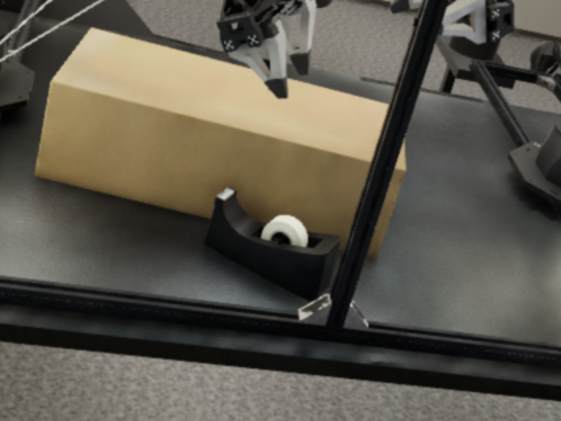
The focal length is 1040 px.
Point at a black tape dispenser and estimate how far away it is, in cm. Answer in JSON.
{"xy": [268, 259], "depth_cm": 117.2}
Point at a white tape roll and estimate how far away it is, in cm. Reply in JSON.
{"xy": [277, 228], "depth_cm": 117.6}
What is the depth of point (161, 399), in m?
2.026
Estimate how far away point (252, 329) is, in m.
1.086
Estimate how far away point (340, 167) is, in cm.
123.4
